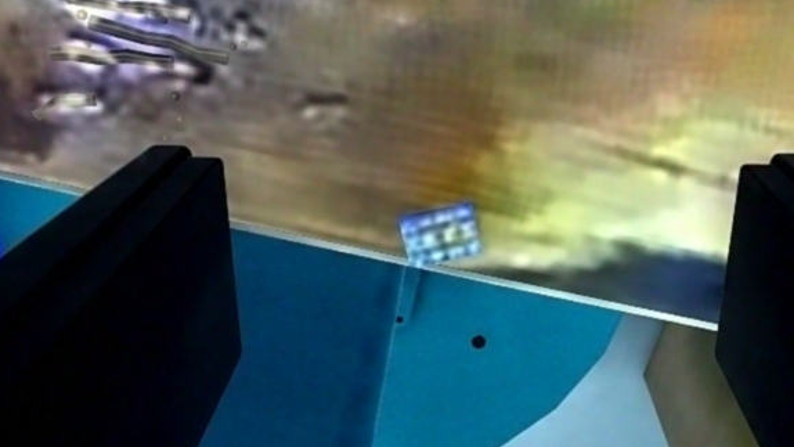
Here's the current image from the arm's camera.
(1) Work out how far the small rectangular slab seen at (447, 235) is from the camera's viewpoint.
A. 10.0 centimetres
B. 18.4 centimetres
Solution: A
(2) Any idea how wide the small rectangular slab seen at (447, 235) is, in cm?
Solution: 1.0 centimetres
